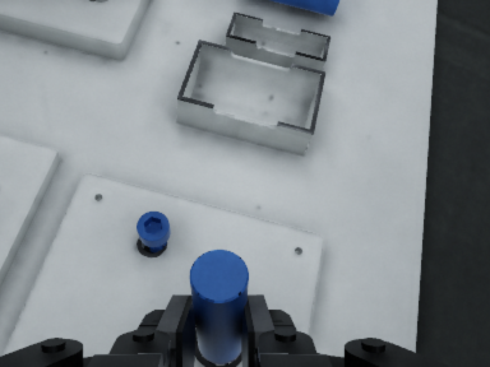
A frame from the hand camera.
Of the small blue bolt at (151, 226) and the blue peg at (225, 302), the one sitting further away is the small blue bolt.
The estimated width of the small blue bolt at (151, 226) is 0.012 metres.
